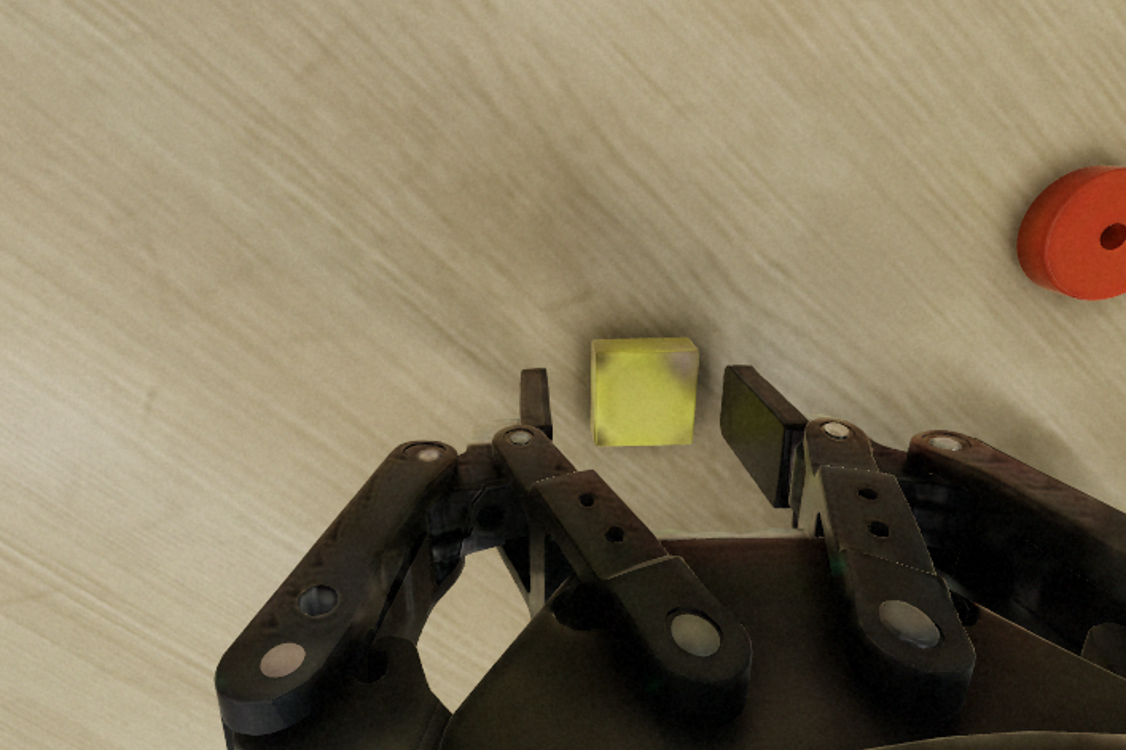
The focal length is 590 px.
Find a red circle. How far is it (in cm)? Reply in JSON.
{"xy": [1083, 230], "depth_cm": 15.8}
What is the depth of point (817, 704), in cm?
6.6
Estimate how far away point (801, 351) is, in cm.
17.9
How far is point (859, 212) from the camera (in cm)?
16.7
